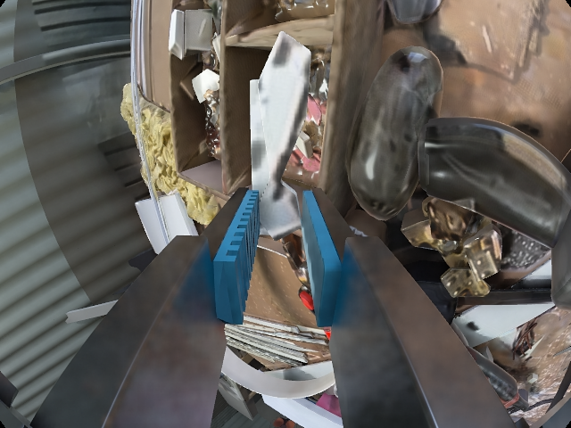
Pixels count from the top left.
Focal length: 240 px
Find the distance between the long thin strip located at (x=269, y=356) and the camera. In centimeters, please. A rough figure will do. 51
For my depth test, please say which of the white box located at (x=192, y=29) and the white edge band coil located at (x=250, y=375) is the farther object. white edge band coil
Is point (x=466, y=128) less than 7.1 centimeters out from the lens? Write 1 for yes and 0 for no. 0
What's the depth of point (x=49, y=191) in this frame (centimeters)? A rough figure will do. 61
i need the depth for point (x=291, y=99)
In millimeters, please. 71
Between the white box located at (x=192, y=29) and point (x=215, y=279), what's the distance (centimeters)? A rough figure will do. 28
